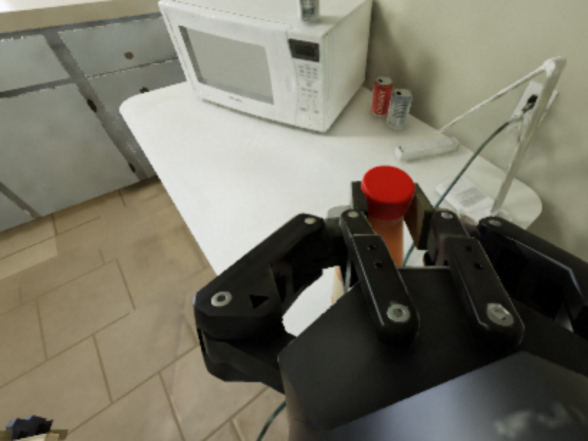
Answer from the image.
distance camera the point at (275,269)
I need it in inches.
3.9 inches
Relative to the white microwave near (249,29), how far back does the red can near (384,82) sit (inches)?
4.8 inches
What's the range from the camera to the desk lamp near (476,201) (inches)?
27.1 inches
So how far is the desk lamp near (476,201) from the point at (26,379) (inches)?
65.7 inches
